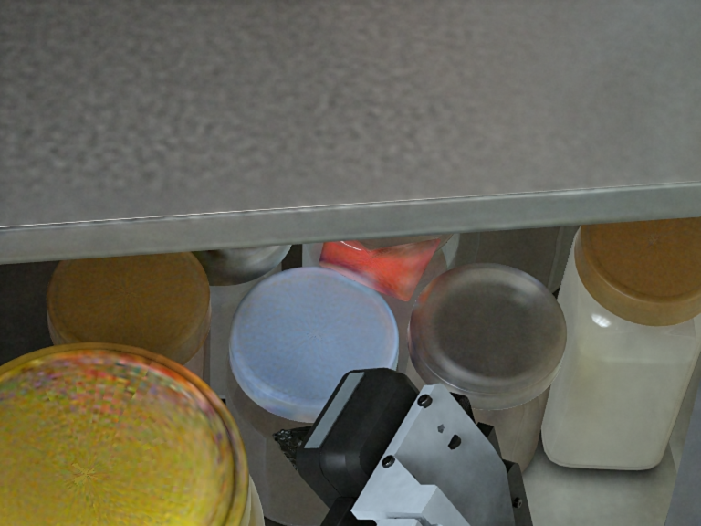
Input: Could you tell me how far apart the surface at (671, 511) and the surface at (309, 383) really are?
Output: 46.3 cm
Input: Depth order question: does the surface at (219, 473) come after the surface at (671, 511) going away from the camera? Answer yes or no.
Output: yes
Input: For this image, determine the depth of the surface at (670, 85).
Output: 58.1 cm
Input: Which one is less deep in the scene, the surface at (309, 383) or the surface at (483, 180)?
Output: the surface at (483, 180)
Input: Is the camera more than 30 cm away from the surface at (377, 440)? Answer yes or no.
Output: yes
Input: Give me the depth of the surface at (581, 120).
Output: 57.1 cm
